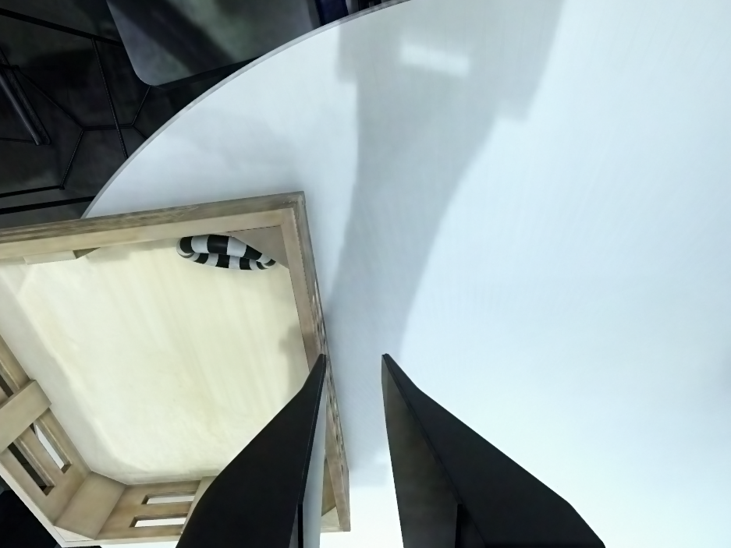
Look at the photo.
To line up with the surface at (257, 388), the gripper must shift left.
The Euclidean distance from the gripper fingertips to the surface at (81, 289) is 234 mm.
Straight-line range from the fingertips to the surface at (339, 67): 168 mm.
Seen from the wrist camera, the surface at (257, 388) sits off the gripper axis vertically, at 88 mm down.
